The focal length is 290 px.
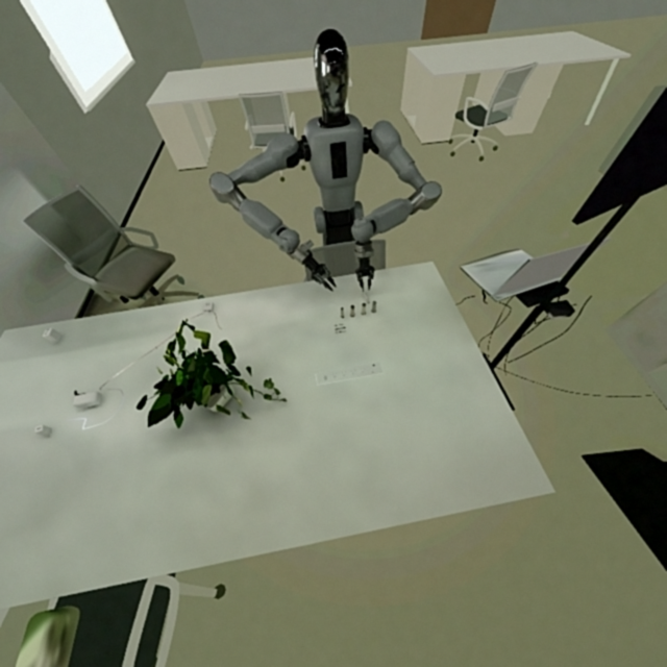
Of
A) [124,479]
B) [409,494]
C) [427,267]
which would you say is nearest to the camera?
[409,494]

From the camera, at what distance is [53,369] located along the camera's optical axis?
135.6 centimetres

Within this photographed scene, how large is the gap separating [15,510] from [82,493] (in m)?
0.229

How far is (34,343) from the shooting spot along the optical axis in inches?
57.09

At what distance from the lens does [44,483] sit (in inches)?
42.31

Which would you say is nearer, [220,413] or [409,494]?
[409,494]

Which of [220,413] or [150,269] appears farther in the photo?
[150,269]

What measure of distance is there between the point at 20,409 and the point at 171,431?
2.332 ft

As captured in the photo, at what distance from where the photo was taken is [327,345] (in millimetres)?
1353

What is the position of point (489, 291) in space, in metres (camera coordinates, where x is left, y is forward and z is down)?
(-0.673, 1.255, -0.182)

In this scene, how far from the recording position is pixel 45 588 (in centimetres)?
90.0

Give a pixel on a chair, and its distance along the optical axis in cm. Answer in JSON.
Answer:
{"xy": [121, 261], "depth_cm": 215.9}

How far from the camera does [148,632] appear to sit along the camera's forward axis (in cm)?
107.0

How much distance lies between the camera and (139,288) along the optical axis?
6.539ft

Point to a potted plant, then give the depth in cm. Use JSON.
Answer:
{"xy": [215, 384], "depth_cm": 106.7}

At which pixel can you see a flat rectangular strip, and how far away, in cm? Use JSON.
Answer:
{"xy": [326, 377], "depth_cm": 125.5}

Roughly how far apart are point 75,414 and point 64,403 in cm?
9.0

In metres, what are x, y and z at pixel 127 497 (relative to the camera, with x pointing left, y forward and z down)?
(0.732, 1.032, 0.584)

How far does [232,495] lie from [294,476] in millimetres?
221

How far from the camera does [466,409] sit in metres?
1.150
